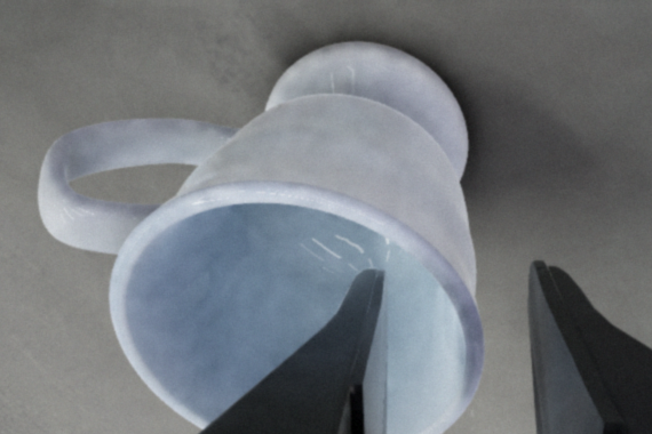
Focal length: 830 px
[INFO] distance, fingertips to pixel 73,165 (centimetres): 10
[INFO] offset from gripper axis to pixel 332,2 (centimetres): left: 3, up: 7
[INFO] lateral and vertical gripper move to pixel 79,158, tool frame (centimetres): left: 9, up: 3
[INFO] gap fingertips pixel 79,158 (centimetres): 10
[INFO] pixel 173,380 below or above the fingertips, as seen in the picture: below
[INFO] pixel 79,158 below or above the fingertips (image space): above
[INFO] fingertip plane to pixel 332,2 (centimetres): 8
